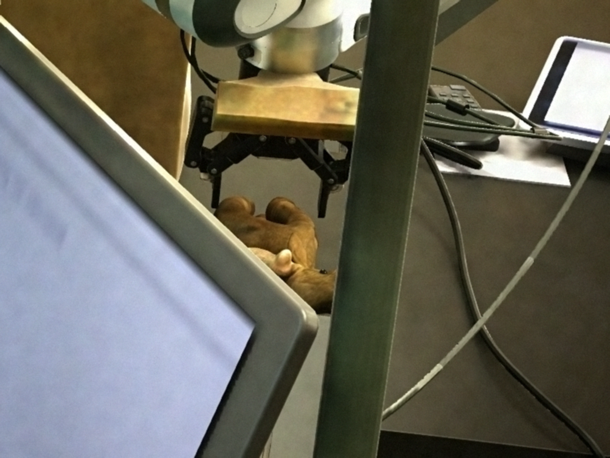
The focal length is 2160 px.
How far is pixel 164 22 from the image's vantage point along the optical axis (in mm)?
1888

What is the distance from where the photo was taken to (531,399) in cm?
170.4

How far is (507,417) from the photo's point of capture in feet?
5.487

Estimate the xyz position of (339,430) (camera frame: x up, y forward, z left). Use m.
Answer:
(-0.103, 1.100, -0.018)

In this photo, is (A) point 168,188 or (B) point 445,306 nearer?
(A) point 168,188

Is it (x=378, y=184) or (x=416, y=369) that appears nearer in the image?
(x=378, y=184)

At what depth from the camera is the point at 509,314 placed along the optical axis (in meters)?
1.843

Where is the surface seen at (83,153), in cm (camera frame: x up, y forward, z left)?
(2.9, 82.2, 8.4)

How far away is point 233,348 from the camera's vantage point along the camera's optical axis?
0.706 m

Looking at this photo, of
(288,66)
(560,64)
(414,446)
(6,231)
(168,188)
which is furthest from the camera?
(560,64)

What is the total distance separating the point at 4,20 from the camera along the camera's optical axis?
922 mm

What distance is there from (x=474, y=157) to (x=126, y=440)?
4.522 ft

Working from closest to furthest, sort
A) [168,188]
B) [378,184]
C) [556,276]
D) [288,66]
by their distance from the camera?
[168,188] < [378,184] < [288,66] < [556,276]

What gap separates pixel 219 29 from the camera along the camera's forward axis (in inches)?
64.60

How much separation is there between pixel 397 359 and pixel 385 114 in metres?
0.722

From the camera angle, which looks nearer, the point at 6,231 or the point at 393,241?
the point at 6,231

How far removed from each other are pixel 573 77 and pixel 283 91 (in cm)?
59.7

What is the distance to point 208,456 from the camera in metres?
0.711

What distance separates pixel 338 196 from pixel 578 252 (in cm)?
23.3

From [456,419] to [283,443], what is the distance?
0.319m

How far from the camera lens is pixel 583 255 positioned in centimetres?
197.8

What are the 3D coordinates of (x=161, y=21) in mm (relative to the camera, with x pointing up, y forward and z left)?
(182, 1888, 125)

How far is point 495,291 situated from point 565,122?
1.125 feet
